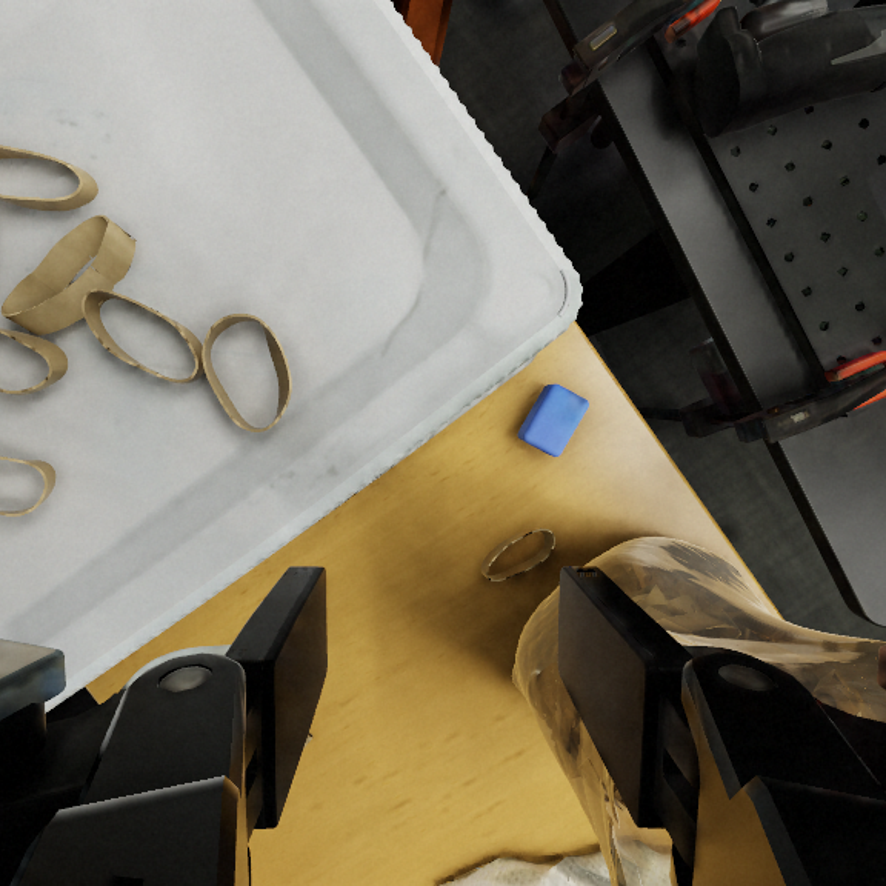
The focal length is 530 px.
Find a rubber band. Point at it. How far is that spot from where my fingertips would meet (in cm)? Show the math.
Where the fingertips would meet: pixel (443, 613), depth ≈ 10.4 cm
Rubber band: pixel (520, 569), depth ≈ 37.2 cm
Forward = object depth - fingertip depth = 37.2 - 10.4 = 26.8 cm
Right of the fingertips ≈ 6.8 cm
Down from the fingertips ≈ 5.6 cm
Total distance = sqrt(forward^2 + right^2 + down^2) = sqrt(26.8^2 + 6.8^2 + 5.6^2) = 28.2 cm
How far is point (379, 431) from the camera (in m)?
0.217
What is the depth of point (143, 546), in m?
0.229
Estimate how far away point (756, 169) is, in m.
0.339
